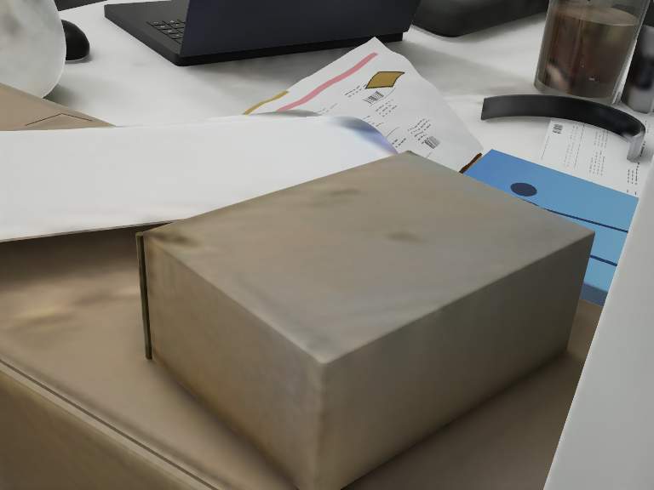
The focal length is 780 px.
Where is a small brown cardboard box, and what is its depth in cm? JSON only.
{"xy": [341, 381], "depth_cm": 21.1}
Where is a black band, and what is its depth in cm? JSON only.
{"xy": [502, 105], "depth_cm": 74.4}
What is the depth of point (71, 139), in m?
0.390
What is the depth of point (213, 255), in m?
0.244
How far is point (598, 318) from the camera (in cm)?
32.5
